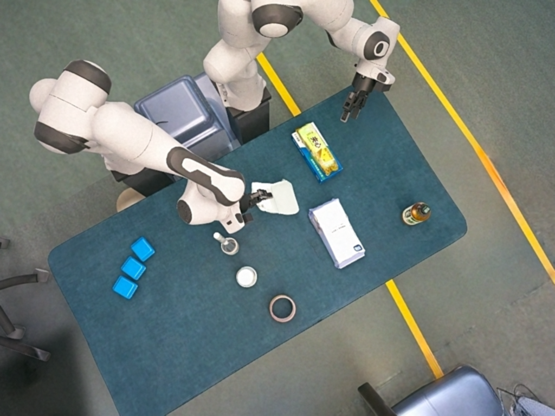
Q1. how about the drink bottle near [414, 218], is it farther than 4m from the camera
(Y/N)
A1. N.

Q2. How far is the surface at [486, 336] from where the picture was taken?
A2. 2.28m.

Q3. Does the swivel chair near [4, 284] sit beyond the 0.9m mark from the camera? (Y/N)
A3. Y.

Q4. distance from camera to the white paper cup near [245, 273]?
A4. 1.50m.

